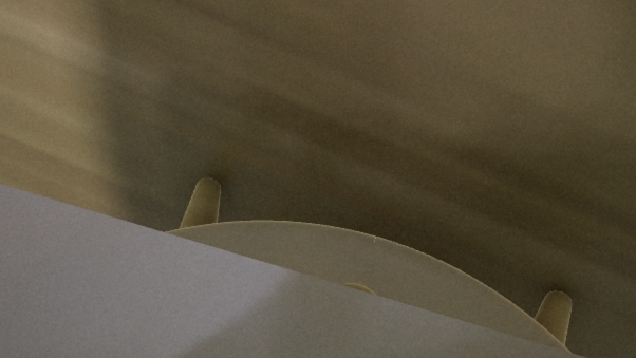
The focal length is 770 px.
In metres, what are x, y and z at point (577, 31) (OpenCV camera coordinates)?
(0.063, -0.036, 0.189)

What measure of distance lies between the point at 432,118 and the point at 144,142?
0.118 m

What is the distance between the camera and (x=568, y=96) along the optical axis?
206 mm

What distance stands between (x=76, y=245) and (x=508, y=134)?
135 millimetres

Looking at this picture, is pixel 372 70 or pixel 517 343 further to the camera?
pixel 372 70

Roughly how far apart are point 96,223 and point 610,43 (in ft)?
0.423

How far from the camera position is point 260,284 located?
0.437ft

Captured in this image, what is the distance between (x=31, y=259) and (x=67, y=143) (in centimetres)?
18.7

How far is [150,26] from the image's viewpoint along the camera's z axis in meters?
0.239

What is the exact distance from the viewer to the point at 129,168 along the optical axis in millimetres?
310

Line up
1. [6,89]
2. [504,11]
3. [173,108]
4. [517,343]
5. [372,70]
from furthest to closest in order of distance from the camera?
[6,89] → [173,108] → [372,70] → [504,11] → [517,343]

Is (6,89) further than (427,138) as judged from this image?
Yes

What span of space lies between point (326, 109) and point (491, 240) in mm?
75

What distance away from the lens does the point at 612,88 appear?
0.654 feet

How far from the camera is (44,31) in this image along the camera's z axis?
10.19 inches

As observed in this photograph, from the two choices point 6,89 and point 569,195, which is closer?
point 569,195

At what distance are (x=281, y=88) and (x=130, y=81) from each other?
5.9 cm

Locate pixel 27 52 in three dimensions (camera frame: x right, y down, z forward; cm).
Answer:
(-10.3, -4.5, 27.1)

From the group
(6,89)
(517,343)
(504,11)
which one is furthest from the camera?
(6,89)

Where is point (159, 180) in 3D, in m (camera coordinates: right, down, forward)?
(-0.064, 0.000, 0.309)

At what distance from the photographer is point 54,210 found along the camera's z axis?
0.139 meters

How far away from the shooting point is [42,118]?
302 mm

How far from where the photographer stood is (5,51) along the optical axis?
275 millimetres
